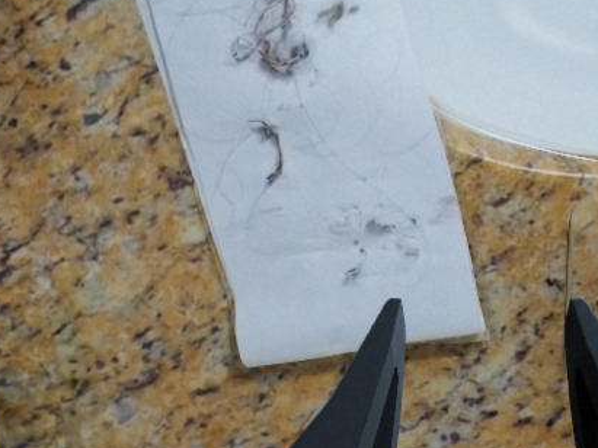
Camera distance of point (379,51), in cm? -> 18.1
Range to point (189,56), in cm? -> 21.1
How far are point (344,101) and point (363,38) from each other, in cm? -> 2.4
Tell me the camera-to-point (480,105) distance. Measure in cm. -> 22.7
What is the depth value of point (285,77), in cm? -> 19.9
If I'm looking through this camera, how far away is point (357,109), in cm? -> 18.8
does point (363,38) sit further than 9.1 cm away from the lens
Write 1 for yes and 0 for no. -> 1
